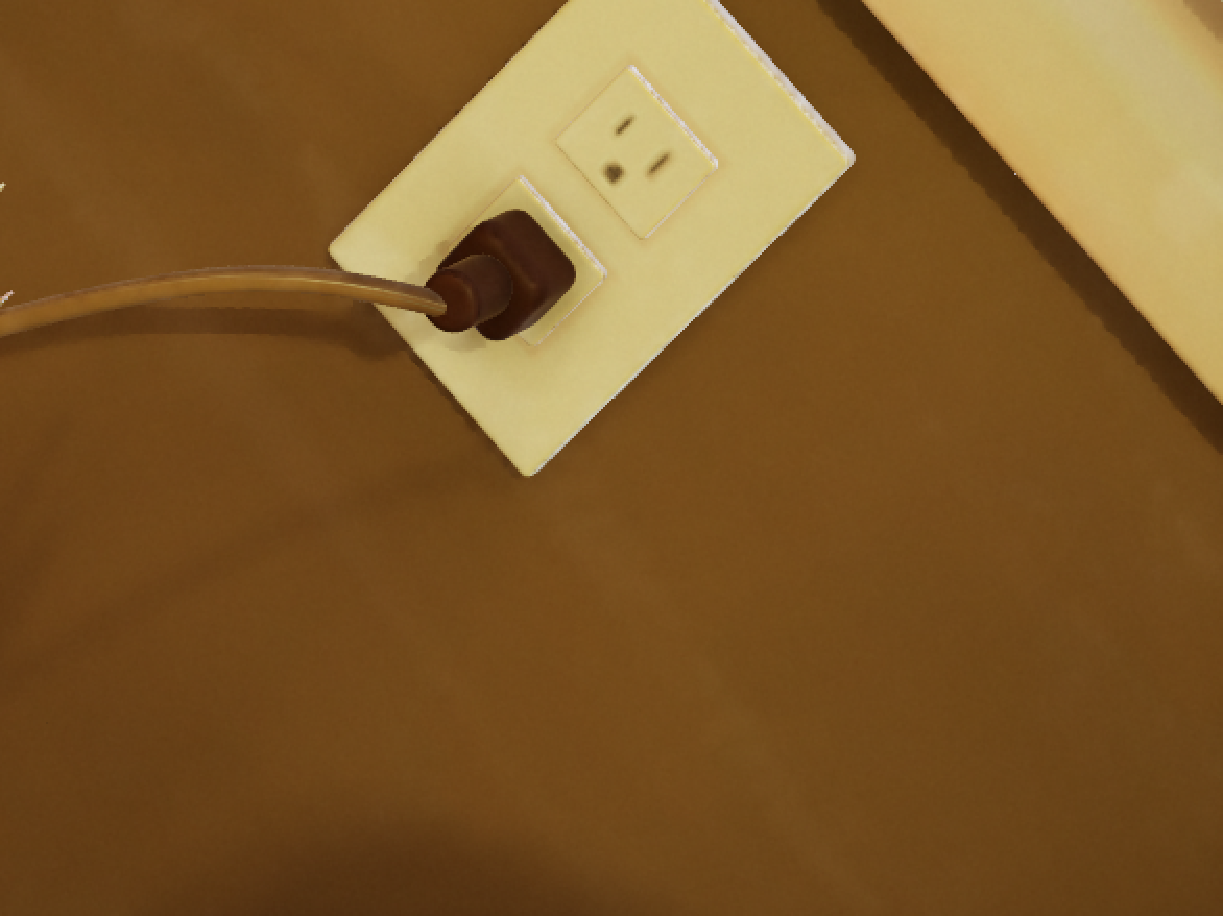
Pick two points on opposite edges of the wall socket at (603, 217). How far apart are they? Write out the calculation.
Physical size ≈ 7.4 cm
Edge pixels: (480, 91), (698, 315)
Size in pixels = √((698 - 480)² + (315 - 91)²) = 313 px
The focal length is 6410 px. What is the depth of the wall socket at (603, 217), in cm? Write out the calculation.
Depth = focal length × physical size / size in pixels = 6410 × 7.4 / 313 = 151.5 cm
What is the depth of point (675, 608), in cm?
152.4
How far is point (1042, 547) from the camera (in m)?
1.481
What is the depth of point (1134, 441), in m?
1.466
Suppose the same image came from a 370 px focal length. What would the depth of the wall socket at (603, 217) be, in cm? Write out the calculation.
Depth = focal length × physical size / size in pixels = 370 × 7.4 / 313 = 8.7 cm
